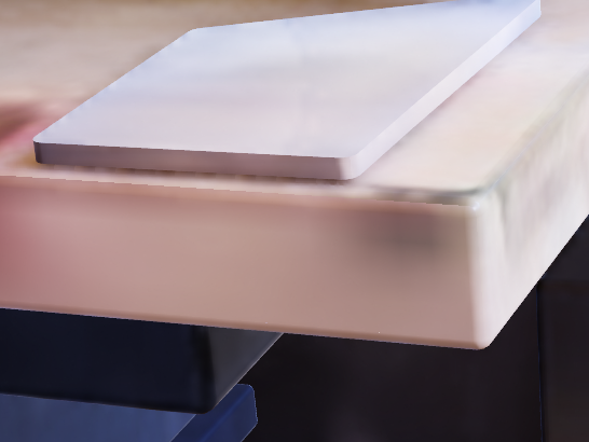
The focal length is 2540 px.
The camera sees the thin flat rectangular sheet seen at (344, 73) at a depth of 351 millimetres.
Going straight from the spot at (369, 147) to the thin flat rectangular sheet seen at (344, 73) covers 28 millimetres.
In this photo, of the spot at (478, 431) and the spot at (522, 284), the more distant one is the spot at (478, 431).
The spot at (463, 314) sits 319 millimetres from the camera.
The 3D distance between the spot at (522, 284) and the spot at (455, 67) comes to 36 millimetres.
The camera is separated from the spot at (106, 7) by 404 millimetres.
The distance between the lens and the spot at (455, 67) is 349 millimetres.
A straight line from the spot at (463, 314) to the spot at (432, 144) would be 26 millimetres long.
